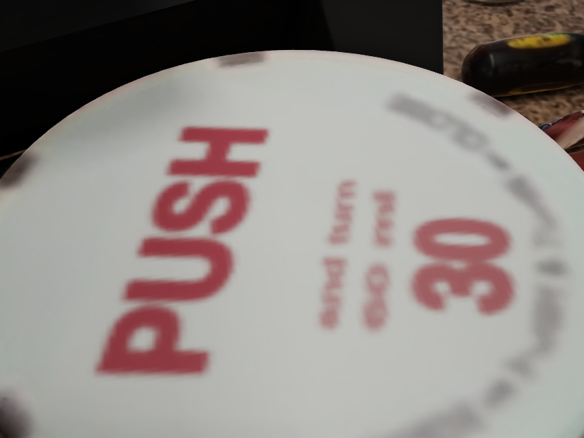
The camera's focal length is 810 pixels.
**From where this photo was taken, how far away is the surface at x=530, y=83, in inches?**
16.0 in

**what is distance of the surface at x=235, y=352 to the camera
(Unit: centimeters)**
6.0 cm

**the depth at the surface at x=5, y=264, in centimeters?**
6.7 cm

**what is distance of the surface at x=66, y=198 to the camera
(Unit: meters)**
0.072 m

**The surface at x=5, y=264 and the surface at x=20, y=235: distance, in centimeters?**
0.3 cm

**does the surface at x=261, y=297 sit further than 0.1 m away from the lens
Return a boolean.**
False

